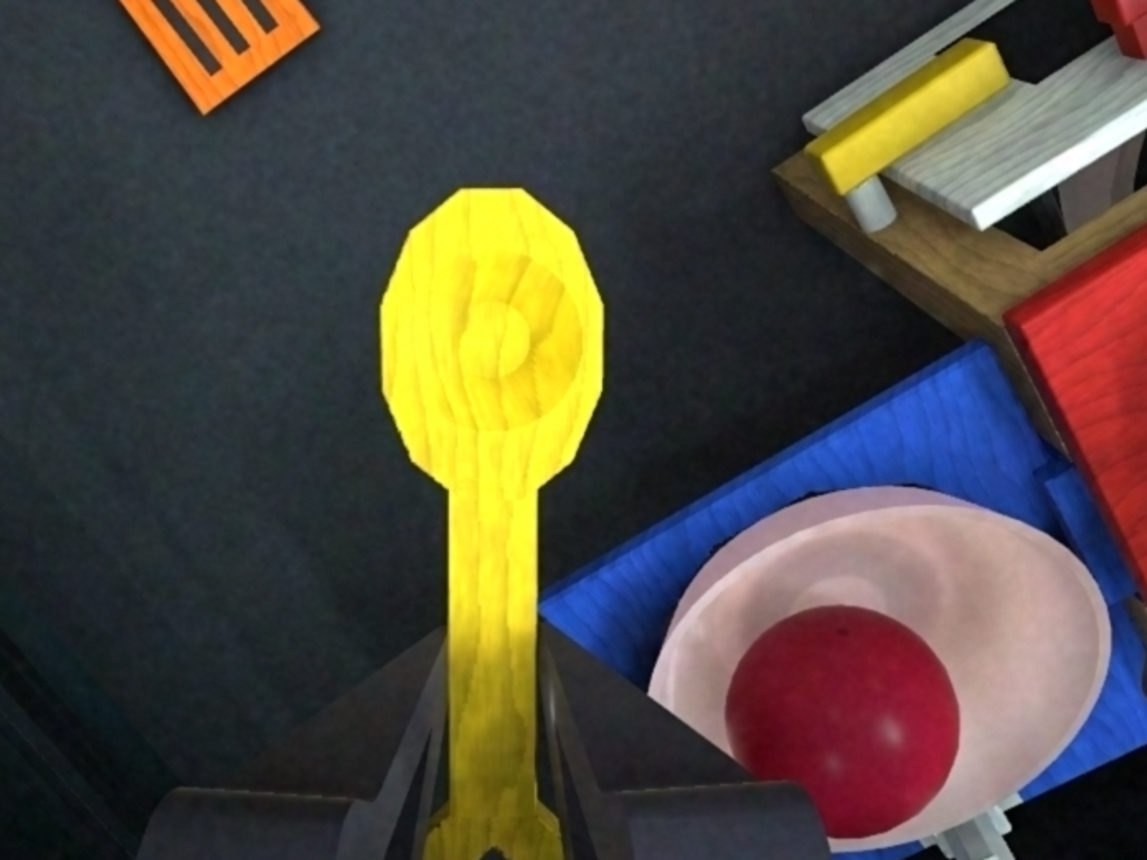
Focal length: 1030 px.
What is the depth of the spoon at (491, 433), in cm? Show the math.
True span ≈ 10.4 cm
Edge pixels: (491, 188), (491, 846)
Span in pixels = 846 - 188 = 658 px
Distance = focal length · true span / span in pixels = 1030 · 10.4 / 658 = 16.3 cm
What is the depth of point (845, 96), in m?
0.30
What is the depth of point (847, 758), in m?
0.21
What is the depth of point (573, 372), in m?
0.16
